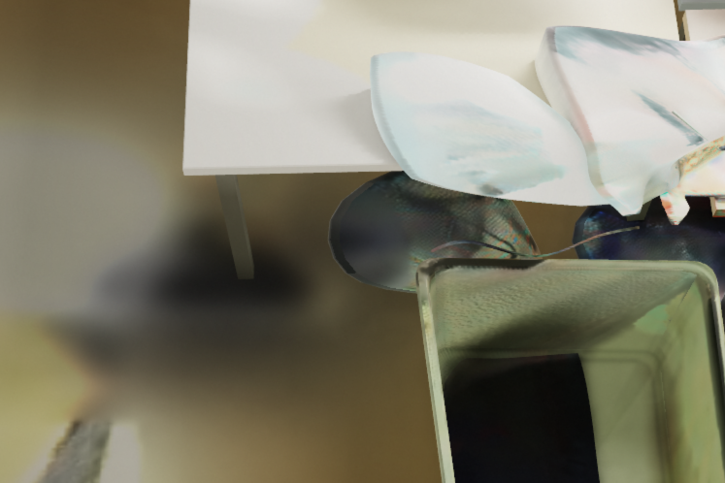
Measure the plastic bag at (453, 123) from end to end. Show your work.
True span ≈ 51.5 cm
Edge pixels: (371, 107), (585, 150)
Span in the image = √((585 - 371)² + (150 - 107)²) = 218 px
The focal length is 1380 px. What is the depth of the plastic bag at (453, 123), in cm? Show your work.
Depth = focal length · true span / span in the image = 1380 · 51.5 / 218 = 326.0 cm
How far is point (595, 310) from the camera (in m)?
3.65
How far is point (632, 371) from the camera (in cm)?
386.0
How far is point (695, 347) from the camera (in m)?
3.52
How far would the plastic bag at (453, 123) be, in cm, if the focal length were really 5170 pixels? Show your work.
Depth = focal length · true span / span in the image = 5170 · 51.5 / 218 = 1221.4 cm
